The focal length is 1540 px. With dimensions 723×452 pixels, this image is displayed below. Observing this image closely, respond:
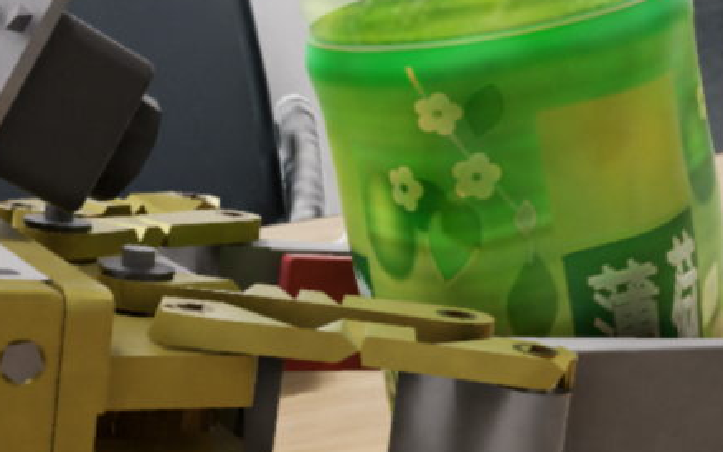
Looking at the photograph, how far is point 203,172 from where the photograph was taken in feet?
4.91

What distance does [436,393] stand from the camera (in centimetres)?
21.0

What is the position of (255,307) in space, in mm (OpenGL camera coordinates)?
(-14, -11, -213)

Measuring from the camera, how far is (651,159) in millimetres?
240

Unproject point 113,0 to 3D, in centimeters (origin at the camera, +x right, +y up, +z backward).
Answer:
(-23.3, 21.3, -150.3)

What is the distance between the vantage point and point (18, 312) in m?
0.18

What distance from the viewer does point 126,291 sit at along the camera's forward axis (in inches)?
8.34

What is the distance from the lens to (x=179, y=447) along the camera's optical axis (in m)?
0.21

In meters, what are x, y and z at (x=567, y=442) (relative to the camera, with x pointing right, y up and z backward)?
(0.031, -0.032, -0.228)

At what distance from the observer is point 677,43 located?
244 mm

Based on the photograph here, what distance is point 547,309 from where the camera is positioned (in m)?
0.24

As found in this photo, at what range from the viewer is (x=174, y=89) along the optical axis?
1498mm
